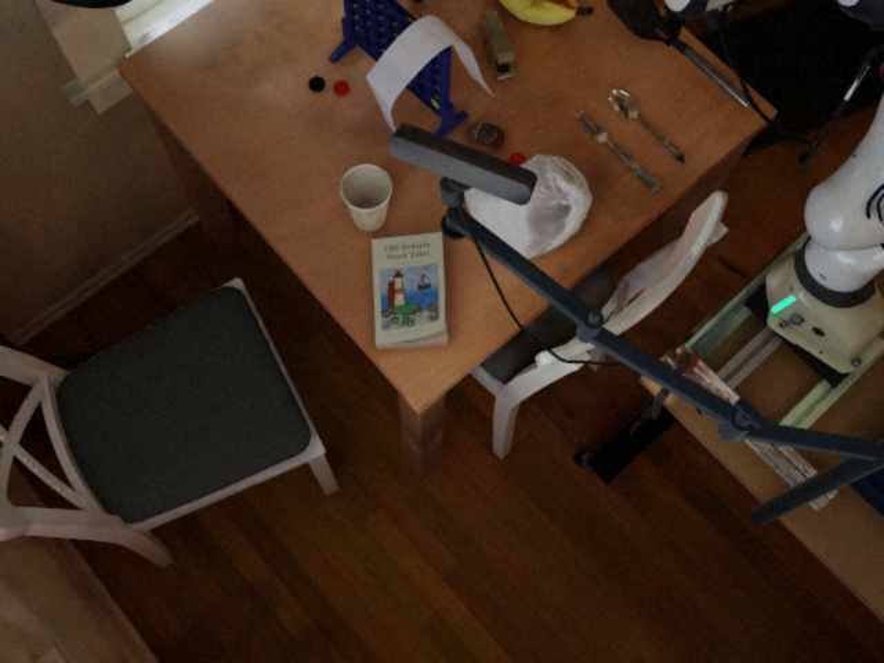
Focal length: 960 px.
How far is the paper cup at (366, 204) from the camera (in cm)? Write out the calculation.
Actual size: about 12.1 cm
Endpoints: (366, 164), (366, 230)
Size in the image = 230 - 164 = 66 px
Depth = focal length * actual size / size in the image = 960 * 12.1 / 66 = 176.0 cm
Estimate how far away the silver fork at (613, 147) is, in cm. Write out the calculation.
Actual size: about 20.9 cm
Endpoints: (577, 114), (657, 189)
Size in the image = sqrt((657 - 577)^2 + (189 - 114)^2) = 110 px
Depth = focal length * actual size / size in the image = 960 * 20.9 / 110 = 182.4 cm
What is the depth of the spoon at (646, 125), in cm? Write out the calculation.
Actual size: about 19.5 cm
Endpoints: (611, 91), (683, 162)
Size in the image = sqrt((683 - 611)^2 + (162 - 91)^2) = 101 px
Depth = focal length * actual size / size in the image = 960 * 19.5 / 101 = 185.3 cm
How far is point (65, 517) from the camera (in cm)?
160.8
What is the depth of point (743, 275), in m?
2.524
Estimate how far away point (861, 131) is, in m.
2.678
